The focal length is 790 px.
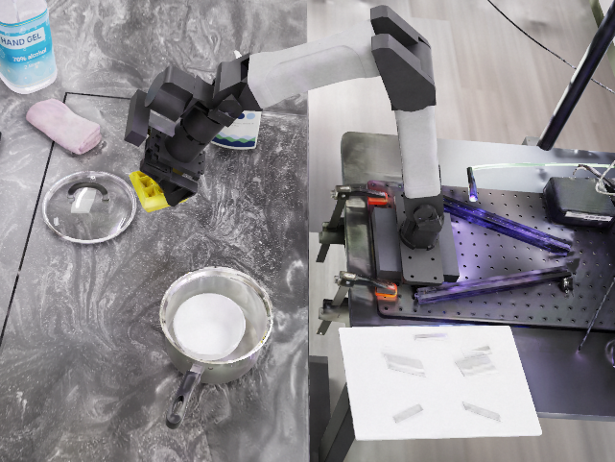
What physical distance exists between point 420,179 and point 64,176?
0.670 metres

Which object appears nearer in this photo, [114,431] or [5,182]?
[114,431]

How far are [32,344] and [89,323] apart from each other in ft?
0.323

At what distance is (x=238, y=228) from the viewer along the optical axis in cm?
146.5

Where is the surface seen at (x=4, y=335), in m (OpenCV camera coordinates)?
(-0.494, 0.170, 1.257)

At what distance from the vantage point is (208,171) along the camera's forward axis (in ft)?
5.052

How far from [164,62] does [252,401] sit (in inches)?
31.96

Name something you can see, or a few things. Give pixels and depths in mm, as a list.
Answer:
- hand sanitizer bottle (17, 19): 1454 mm
- white bowl (211, 329): 1315 mm
- clear glass lid (106, 212): 1409 mm
- white board (407, 401): 1260 mm

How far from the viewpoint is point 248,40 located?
1.796m

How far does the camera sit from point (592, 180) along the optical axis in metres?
1.581

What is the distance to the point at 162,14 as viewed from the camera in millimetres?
1810

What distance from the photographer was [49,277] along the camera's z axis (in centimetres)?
133.8

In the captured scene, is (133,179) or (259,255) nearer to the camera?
(133,179)

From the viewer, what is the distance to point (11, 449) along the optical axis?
1144mm

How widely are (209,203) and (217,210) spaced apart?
0.023 meters

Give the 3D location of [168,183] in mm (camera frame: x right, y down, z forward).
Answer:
(-225, -76, 1273)

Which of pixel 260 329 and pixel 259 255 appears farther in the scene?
pixel 259 255

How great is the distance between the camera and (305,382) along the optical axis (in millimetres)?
1290
